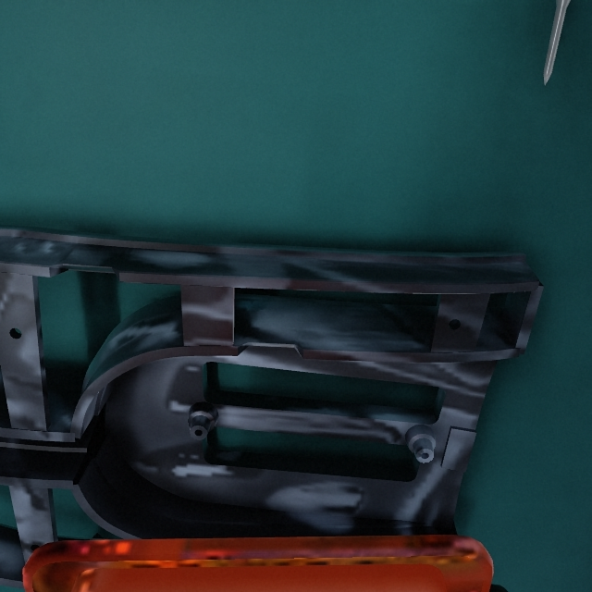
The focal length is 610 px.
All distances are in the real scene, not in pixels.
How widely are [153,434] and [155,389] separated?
14 millimetres

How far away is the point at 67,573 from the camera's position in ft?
0.287

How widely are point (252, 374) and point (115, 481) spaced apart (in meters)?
0.045

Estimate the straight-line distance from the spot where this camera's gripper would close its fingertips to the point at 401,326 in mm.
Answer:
71

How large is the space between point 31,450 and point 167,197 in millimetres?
72

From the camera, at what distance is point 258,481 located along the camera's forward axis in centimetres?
17.0

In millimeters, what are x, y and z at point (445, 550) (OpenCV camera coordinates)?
(21, 36, 87)

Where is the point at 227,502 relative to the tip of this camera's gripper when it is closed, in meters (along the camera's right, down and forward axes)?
(-0.014, 0.008, 0.074)

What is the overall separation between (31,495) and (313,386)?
0.246 ft

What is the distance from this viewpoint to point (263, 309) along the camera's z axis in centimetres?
14.5

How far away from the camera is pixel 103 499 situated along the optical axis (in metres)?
0.155

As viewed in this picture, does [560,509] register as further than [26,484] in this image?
Yes

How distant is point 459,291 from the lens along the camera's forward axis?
130 mm

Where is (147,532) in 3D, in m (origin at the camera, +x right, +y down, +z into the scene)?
(-0.038, 0.061, 0.158)

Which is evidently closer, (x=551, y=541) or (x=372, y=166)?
(x=372, y=166)

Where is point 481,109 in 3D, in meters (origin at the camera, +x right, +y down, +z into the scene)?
(0.041, -0.042, 0.137)

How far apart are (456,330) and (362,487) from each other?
61mm

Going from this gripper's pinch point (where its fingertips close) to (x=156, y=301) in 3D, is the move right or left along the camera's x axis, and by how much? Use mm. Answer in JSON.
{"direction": "left", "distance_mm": 30}

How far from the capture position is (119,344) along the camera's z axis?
0.469 ft

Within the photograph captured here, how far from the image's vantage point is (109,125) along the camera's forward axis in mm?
140

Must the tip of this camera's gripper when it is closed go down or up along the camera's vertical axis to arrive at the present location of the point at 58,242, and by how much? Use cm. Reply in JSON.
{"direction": "up", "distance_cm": 6.2}

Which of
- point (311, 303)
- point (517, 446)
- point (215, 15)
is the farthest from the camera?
point (517, 446)

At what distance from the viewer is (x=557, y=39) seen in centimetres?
11.5

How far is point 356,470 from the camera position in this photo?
17.2 cm

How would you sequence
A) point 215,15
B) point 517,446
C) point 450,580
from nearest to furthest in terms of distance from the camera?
1. point 450,580
2. point 215,15
3. point 517,446

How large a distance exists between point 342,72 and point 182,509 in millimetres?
120
